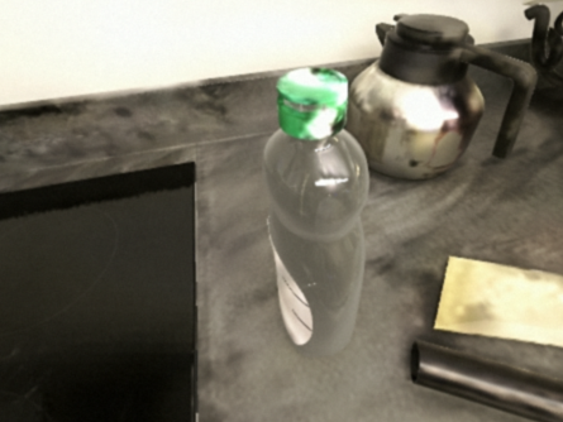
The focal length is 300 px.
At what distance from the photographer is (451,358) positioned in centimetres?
25.1

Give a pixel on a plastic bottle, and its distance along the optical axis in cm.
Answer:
(332, 172), 12.9 cm

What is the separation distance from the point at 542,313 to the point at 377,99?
0.26 meters

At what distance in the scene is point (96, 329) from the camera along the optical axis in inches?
11.63

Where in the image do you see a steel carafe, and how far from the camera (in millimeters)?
[430, 89], 323 millimeters

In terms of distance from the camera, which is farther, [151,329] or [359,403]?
[151,329]

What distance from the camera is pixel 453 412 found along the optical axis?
10.16 inches

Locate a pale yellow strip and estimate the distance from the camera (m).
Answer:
[545,320], 0.286 m

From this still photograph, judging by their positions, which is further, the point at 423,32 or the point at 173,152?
the point at 173,152

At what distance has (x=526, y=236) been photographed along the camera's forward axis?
34.9cm

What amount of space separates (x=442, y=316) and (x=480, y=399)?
0.211 feet

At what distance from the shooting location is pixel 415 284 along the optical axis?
1.046ft

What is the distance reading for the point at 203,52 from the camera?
386mm

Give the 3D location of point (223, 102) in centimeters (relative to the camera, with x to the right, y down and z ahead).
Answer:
(-8.9, -17.1, 42.8)

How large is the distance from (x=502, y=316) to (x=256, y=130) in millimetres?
378

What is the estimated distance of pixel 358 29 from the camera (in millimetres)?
408

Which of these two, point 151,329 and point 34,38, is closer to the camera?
point 151,329

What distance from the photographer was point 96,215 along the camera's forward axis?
37.9cm

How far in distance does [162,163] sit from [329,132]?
1.263ft

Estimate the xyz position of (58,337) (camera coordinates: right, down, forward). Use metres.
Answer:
(-0.197, 0.103, 0.292)
